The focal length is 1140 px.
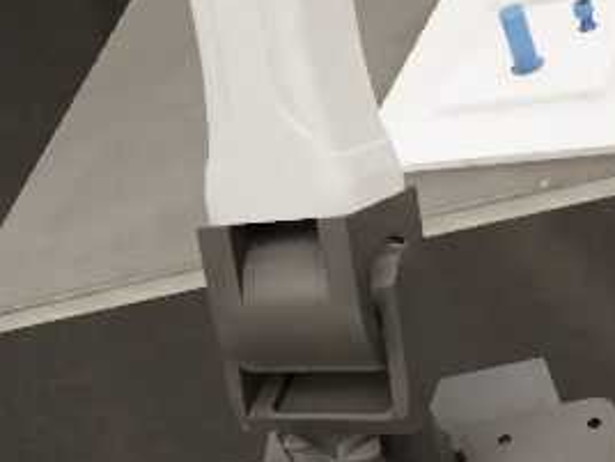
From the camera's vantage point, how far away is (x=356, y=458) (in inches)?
17.48

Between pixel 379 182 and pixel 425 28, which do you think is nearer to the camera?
pixel 379 182

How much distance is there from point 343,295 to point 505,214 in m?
0.269

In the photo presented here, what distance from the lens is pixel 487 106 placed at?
27.68 inches

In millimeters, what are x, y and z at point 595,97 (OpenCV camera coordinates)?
(171, -79, 668)

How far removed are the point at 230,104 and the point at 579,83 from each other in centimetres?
31.5

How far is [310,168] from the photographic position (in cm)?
41.4

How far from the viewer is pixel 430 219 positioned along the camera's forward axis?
67.3cm

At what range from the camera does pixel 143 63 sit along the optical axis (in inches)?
39.21

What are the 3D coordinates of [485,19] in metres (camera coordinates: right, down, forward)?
(0.123, -0.146, 0.783)

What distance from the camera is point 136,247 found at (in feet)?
2.482

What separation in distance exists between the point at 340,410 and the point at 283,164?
10.4 centimetres

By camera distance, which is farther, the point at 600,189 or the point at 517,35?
the point at 517,35

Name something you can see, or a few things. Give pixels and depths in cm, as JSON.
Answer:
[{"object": "blue peg", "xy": [522, 49], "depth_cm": 69.6}]

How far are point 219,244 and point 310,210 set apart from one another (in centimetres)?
4.2

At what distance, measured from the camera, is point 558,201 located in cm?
65.0

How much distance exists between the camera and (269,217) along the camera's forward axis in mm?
428

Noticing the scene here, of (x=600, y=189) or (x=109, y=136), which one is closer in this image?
(x=600, y=189)
